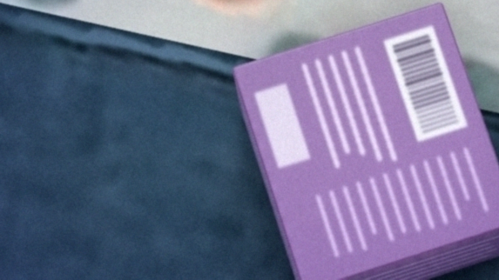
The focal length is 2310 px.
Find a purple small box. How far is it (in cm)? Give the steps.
Location: (353, 169)
Endpoints: (267, 193), (484, 123)
Span in pixels = √((484 − 267)² + (193 − 123)²) = 228 px
True span ≈ 6.3 cm
Depth = focal length × true span ÷ span in pixels = 2310 × 6.3 ÷ 228 = 63.8 cm
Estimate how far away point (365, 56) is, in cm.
63.8
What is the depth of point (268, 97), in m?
0.64
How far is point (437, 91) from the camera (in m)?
0.64
